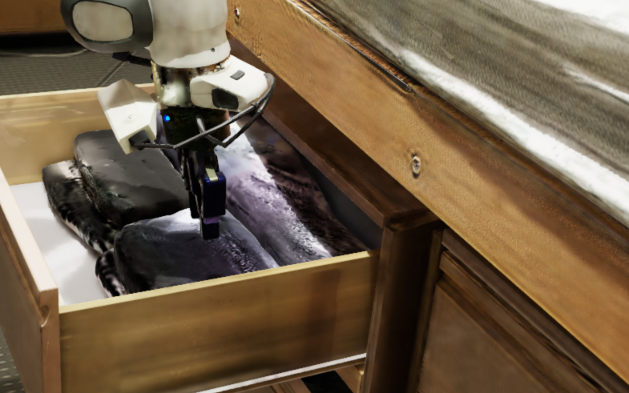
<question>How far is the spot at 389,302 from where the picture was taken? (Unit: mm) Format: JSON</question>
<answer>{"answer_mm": 1183}</answer>
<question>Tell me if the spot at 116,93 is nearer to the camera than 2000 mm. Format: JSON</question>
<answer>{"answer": true}</answer>
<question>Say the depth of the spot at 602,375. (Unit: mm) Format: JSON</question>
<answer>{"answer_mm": 905}</answer>
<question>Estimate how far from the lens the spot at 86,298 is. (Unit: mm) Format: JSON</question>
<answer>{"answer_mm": 1307}</answer>
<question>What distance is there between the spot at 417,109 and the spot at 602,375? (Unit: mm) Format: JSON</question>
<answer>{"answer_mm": 315}</answer>
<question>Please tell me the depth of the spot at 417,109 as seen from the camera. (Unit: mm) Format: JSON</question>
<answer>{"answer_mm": 999}</answer>
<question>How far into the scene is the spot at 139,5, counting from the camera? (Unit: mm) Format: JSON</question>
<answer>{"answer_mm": 1038}</answer>
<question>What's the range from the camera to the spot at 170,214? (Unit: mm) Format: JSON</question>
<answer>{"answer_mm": 1401}</answer>
